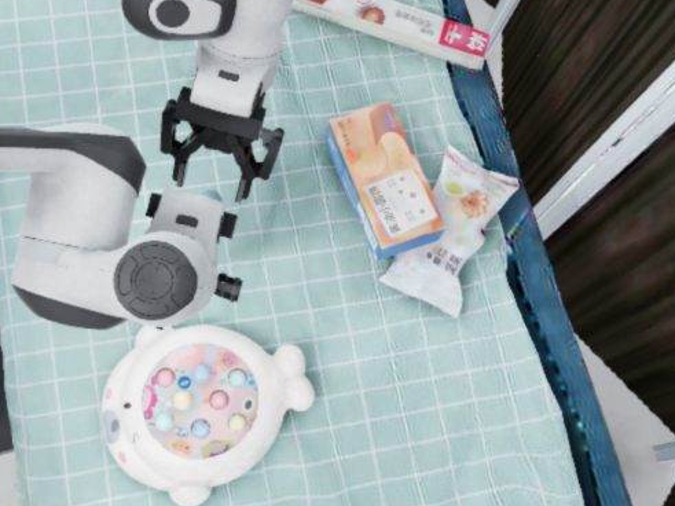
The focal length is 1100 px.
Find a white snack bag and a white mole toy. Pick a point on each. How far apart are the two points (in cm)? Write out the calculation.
White snack bag: at (441, 261), depth ≈ 145.5 cm
White mole toy: at (171, 384), depth ≈ 134.7 cm
Offset in the image plane ≈ 36.9 cm
Depth offset = 145.5 - 134.7 = 10.8 cm
Total distance = sqrt(offset in the image plane^2 + depth offset^2) = sqrt(36.9^2 + 10.8^2) = 38.4 cm
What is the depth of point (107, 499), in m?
1.34
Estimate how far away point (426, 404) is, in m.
1.43
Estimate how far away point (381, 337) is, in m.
1.44
